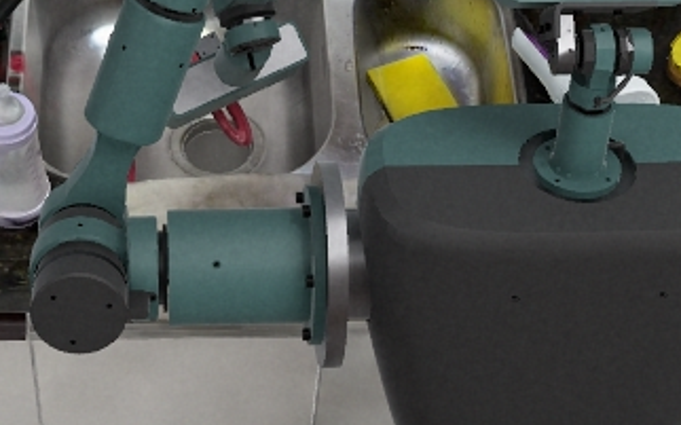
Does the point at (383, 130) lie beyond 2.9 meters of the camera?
Nope
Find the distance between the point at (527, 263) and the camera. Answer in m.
Around 1.26 meters
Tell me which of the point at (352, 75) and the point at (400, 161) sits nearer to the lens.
The point at (400, 161)
